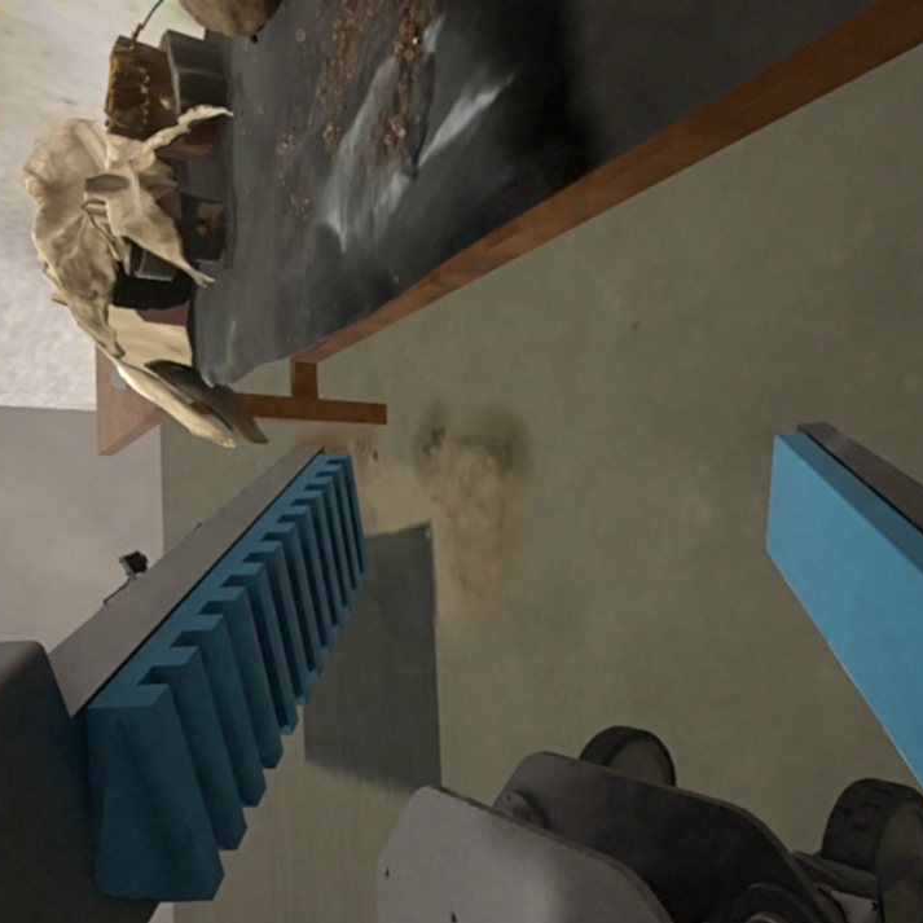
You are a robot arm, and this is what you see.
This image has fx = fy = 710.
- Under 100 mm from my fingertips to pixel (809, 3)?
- no
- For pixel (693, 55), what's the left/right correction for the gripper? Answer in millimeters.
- right: 54 mm
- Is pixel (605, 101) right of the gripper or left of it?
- right
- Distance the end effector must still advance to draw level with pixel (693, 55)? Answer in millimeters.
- 224 mm
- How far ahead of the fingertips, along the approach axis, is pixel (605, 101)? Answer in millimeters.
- 256 mm
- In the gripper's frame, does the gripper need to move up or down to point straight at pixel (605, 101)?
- up
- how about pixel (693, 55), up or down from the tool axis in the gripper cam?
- up
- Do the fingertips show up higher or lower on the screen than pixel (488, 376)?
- lower
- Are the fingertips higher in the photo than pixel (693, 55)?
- no
